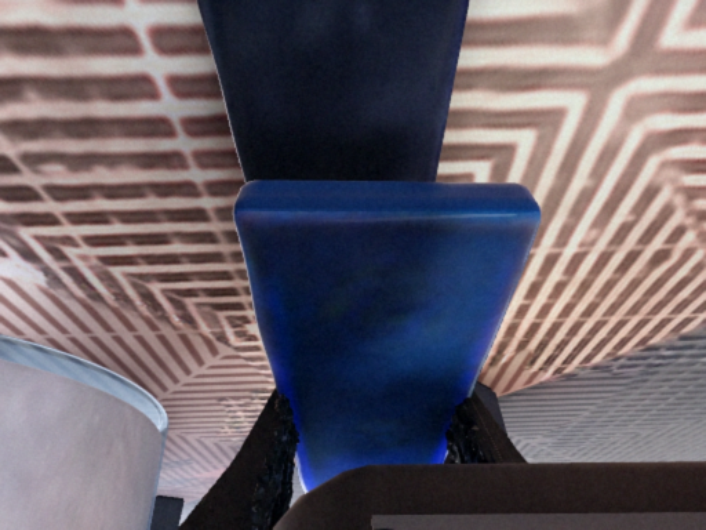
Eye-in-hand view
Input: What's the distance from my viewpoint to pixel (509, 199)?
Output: 0.067 metres
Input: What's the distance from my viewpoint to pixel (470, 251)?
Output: 0.070 metres
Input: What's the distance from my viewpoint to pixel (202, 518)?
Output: 0.073 metres
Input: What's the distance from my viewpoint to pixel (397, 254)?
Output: 0.071 metres
